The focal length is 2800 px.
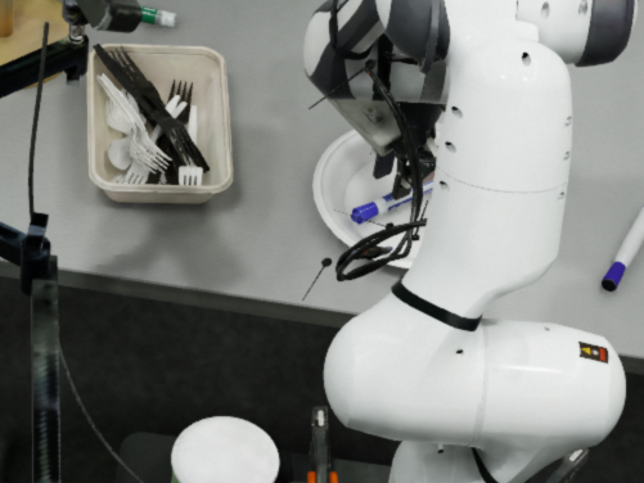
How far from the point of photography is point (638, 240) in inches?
118.71

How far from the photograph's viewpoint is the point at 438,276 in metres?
2.305

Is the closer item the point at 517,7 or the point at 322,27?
the point at 517,7

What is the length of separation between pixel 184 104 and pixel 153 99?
1.50 inches

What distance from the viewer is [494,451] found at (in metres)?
2.372

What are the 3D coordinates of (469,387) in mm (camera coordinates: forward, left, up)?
(2326, -123, -121)

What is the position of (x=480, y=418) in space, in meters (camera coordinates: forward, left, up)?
(2.335, -0.132, -0.147)

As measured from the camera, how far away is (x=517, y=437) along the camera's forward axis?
2349 mm

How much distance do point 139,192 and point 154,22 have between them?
29.7 centimetres

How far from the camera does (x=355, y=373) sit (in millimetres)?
2327

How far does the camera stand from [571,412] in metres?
2.338

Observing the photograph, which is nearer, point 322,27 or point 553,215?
point 553,215

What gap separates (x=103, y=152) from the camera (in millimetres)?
3019

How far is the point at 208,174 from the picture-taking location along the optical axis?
9.916 ft

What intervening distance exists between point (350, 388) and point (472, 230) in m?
0.173

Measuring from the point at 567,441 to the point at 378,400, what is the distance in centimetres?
16.7

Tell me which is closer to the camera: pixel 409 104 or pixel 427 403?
pixel 427 403
